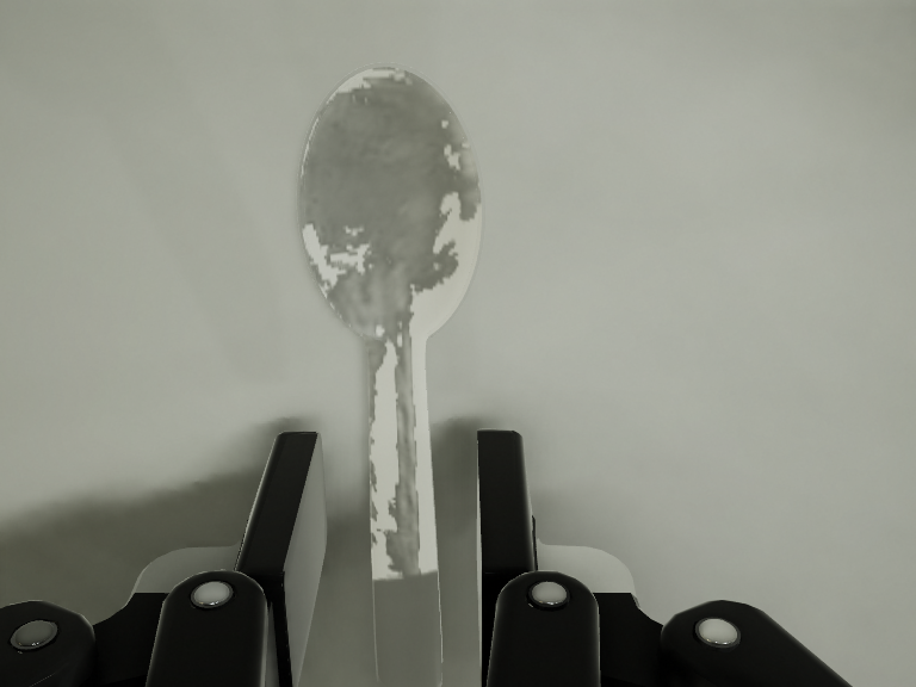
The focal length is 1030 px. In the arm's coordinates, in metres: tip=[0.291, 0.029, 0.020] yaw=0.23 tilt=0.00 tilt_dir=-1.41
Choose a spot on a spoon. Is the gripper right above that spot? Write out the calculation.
Spoon: at (363, 215)
Spot straight below the gripper: (404, 462)
Offset right in the image ~ -0.005 m
Offset up in the image ~ 0.041 m
Image right, in the arm's axes = (cos(yaw), sin(yaw)) = (cos(0.23), sin(0.23)) = (0.974, 0.228)
Image up, in the arm's axes = (-sin(yaw), cos(yaw)) = (-0.228, 0.974)
Move = offset right * image right + offset up * image up = -0.005 * (0.974, 0.228) + 0.041 * (-0.228, 0.974) = (-0.014, 0.039) m
Goal = tip + move = (0.291, 0.029) + (-0.014, 0.039) = (0.277, 0.068) m
Distance to move = sqrt((-0.014)**2 + 0.039**2) = 0.041 m
Lined up (within 0.02 m)? 0.041 >= 0.02, so no
